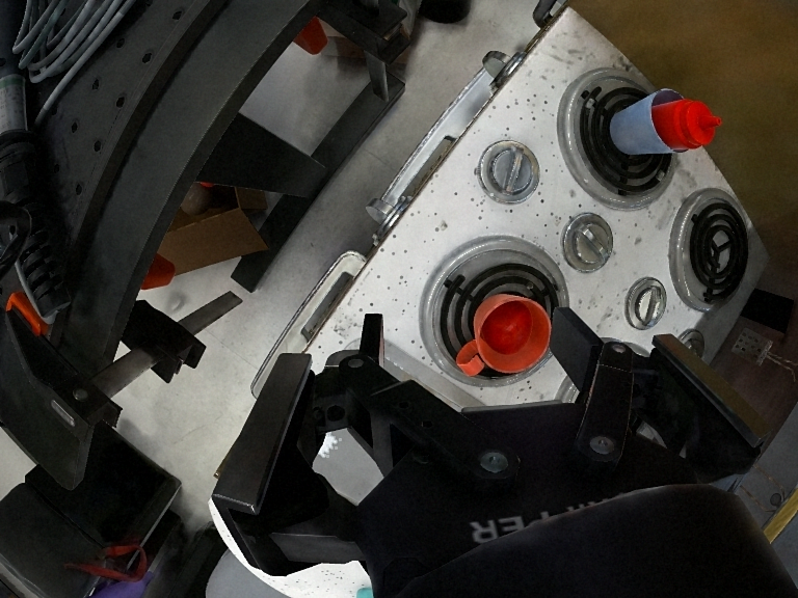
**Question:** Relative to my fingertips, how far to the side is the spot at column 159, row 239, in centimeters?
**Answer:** Something like 15.8cm to the left.

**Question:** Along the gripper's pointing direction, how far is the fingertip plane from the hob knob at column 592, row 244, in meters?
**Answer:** About 0.126m along the axis.

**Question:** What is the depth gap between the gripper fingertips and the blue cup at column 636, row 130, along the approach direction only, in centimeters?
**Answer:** 10.0cm along the approach axis.

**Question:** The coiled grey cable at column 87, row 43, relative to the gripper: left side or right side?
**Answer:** I'm going with left.

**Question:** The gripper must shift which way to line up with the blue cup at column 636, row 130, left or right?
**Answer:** Going by the photo, right.

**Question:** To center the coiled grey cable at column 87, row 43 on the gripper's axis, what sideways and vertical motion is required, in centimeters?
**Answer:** Go 18.9cm to the left and 15.0cm up.

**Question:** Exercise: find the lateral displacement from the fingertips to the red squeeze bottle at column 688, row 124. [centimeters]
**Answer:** Approximately 15.5cm to the right.

